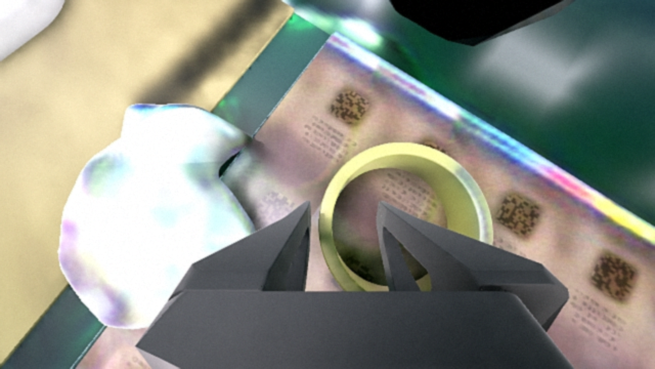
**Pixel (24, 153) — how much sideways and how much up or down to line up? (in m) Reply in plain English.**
Needs 0.214 m left and 0.017 m up to point at pixel (24, 153).

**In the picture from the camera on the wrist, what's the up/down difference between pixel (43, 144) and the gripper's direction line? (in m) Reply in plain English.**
0.022 m up in the tool frame.

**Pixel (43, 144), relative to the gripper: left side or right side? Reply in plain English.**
My answer: left.

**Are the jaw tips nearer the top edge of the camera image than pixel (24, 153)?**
No.

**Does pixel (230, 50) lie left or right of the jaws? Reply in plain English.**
For pixel (230, 50), it's left.

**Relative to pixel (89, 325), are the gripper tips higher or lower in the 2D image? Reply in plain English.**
The gripper tips are higher in the 2D image.

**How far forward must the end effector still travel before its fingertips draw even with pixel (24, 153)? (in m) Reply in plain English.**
Around 0.043 m to go.

